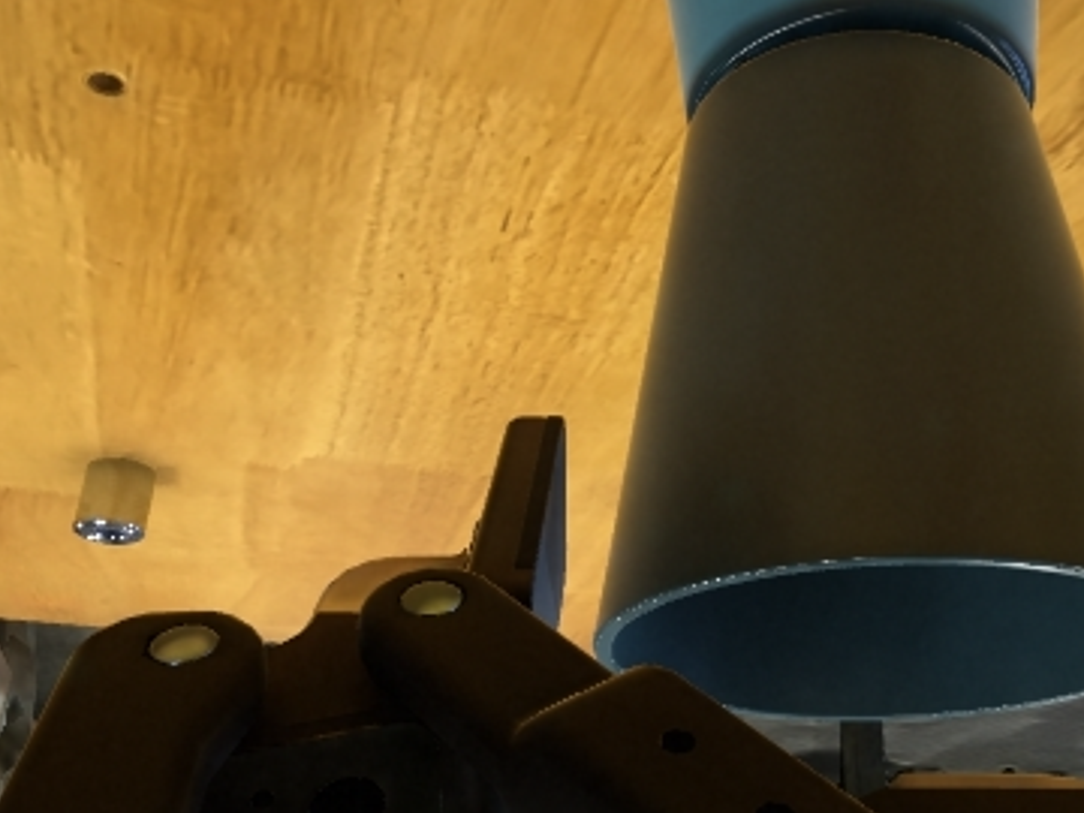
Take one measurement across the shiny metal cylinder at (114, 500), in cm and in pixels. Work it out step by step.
Physical size: about 3.7 cm
Endpoints: (106, 544), (123, 458)
Size in pixels = sqrt((123 - 106)^2 + (544 - 458)^2) = 88 px
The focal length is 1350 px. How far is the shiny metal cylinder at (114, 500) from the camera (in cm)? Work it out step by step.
Depth = focal length * physical size / size in pixels = 1350 * 3.7 / 88 = 56.8 cm
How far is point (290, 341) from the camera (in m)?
0.461
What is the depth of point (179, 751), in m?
0.091
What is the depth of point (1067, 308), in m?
0.173
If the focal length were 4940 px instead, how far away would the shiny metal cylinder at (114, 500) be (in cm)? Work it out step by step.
Depth = focal length * physical size / size in pixels = 4940 * 3.7 / 88 = 207.7 cm
